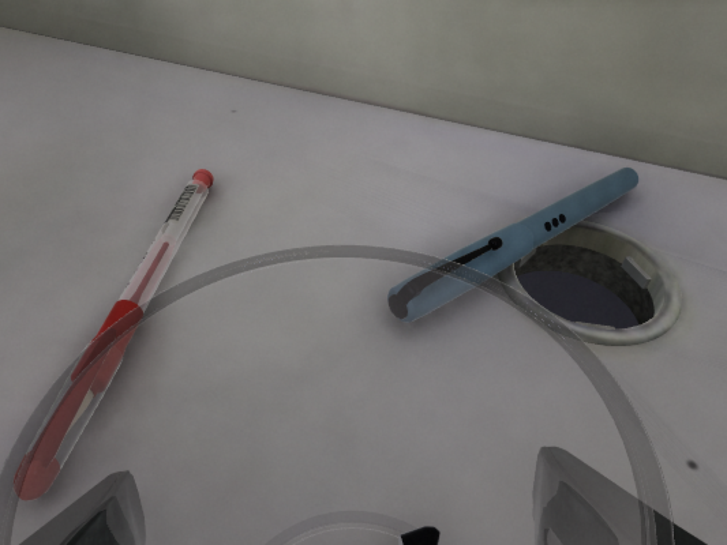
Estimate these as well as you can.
The straight-line distance between the clear red pen @ <197, 191> and the blue pen @ <566, 210> is six inches.
The beige cable hole grommet @ <629, 252> lies at a distance from the spot at pixel <589, 271> of about one inch.
The distance from the camera to the beige cable hole grommet @ <629, 252> is ten inches.
The camera's distance to the blue pen @ <566, 210> comes out to nine inches.
The clear red pen @ <197, 191> is at a depth of ten inches.
